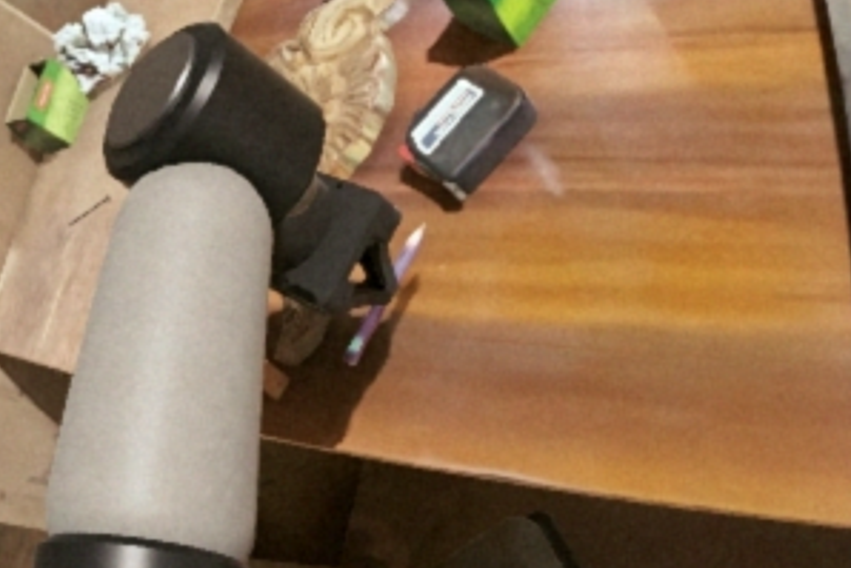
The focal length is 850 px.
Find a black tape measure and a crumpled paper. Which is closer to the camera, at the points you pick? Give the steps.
Black tape measure: at (492, 121), depth ≈ 55.6 cm
Crumpled paper: at (104, 55), depth ≈ 88.3 cm
Compare the depths: 55.6 < 88.3
Closer: black tape measure
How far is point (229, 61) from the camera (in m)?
0.261
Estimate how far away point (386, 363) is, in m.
0.560
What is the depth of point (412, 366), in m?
0.550
